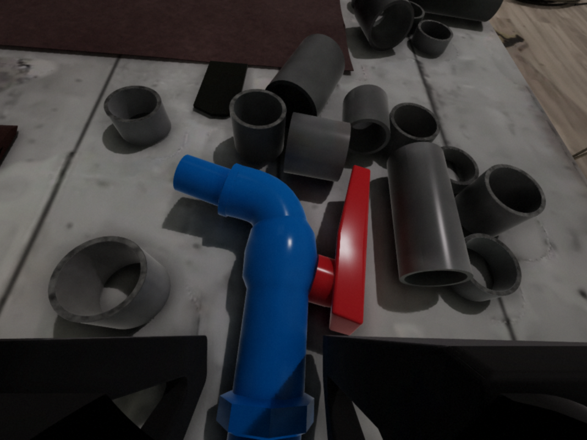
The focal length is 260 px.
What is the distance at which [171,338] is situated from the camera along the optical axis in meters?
0.07

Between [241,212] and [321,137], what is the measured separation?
44 mm

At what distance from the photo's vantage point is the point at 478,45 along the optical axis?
0.653 ft

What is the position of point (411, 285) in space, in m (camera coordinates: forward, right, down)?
(0.107, 0.049, 0.027)

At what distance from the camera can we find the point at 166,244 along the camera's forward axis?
107 millimetres

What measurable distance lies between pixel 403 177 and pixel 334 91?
0.267 feet

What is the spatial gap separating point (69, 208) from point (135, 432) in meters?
0.13

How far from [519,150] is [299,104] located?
0.13m

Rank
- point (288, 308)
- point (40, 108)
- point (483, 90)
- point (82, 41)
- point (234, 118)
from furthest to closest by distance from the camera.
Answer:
1. point (483, 90)
2. point (82, 41)
3. point (40, 108)
4. point (234, 118)
5. point (288, 308)

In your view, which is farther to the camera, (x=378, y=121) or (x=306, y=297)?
(x=378, y=121)

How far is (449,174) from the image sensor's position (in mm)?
137

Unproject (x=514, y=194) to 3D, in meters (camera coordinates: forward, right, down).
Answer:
(0.119, 0.104, -0.012)

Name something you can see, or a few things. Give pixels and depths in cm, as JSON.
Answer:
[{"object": "grey ring", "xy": [72, 280], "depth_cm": 8.3}, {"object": "blue plastic valve", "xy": [276, 355], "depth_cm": 7.2}]

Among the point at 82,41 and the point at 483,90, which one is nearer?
the point at 82,41

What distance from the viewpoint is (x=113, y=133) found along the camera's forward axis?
129 mm

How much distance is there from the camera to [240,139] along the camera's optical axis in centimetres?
11.8

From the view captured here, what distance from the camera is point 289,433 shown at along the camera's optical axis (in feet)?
0.21

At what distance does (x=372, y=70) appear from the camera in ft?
0.56
